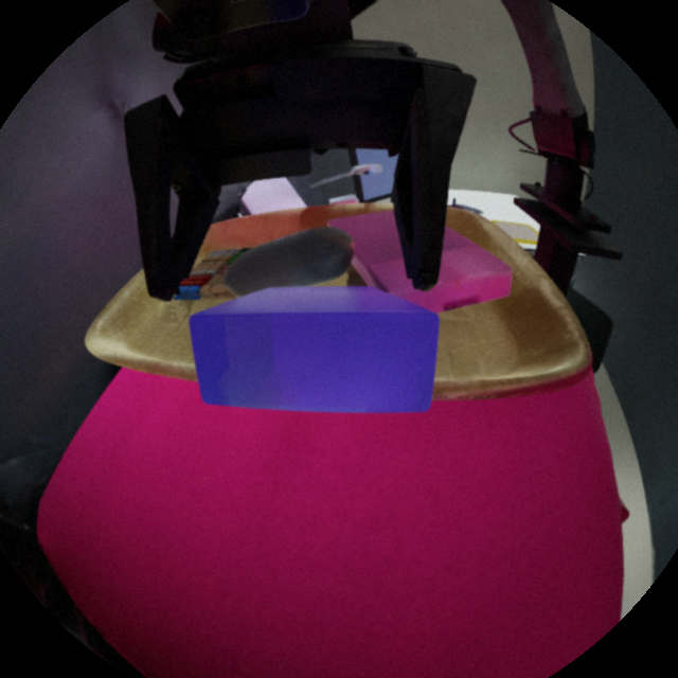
Question: The spot at (184,328) vs the spot at (507,392): is the first one nearer the camera? Format: JSON
Answer: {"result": false}

Question: How far is it from the spot at (507,392) over to the spot at (138,138)? (in cm) Format: JSON
Answer: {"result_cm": 15.8}

Question: What distance separates the spot at (308,171) from the camera? (in cm) Format: JSON
Answer: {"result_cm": 12.2}

Question: Which sits closer to the camera, the spot at (138,138) or the spot at (193,147), in this frame? Format: JSON
Answer: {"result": "spot at (138,138)"}

Question: camera to the spot at (245,111) distance pls
(in cm) Format: JSON
Answer: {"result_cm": 8.3}

Question: Determine the distance from the spot at (193,147) to the spot at (308,171). (in cm) Format: JSON
Answer: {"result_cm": 5.9}

Question: Less than 30 cm from the camera: is that where the spot at (268,141) is? Format: JSON
Answer: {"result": true}

